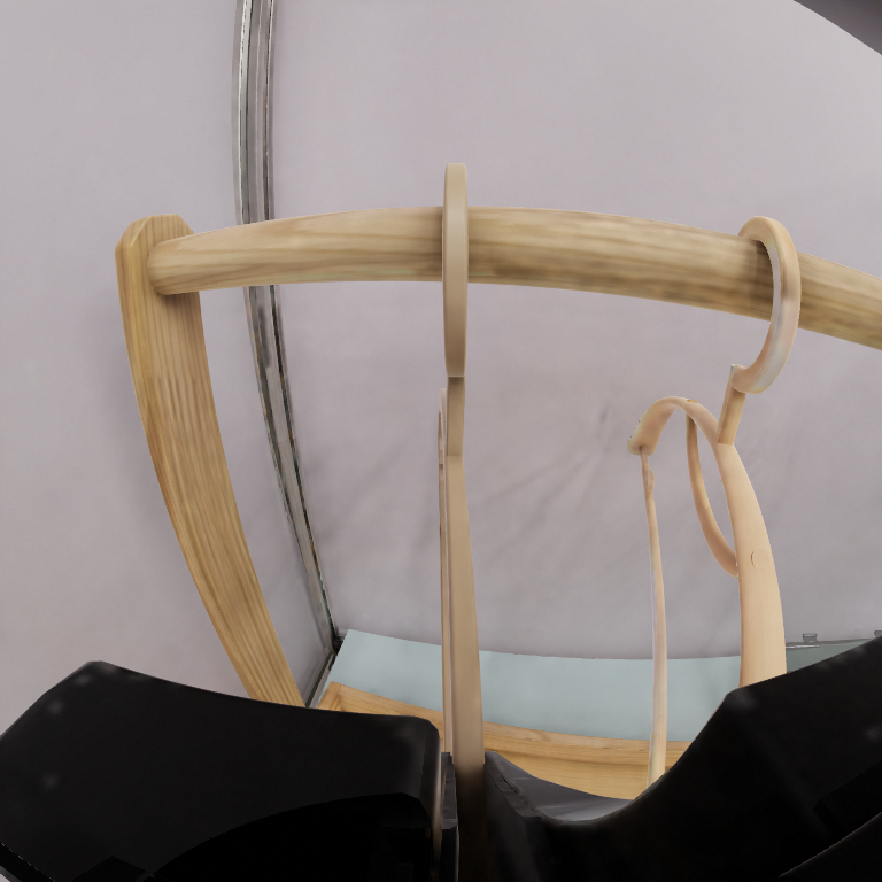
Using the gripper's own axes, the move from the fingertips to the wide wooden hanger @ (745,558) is 8.1 cm to the right, 4.7 cm up and 1.3 cm forward.
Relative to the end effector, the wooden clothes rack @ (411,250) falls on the left.
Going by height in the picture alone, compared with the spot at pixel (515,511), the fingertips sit lower.
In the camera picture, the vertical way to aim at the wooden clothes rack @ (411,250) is up.
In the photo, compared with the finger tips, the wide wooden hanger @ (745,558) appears higher.
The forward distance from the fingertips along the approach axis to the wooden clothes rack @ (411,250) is 6.7 cm.
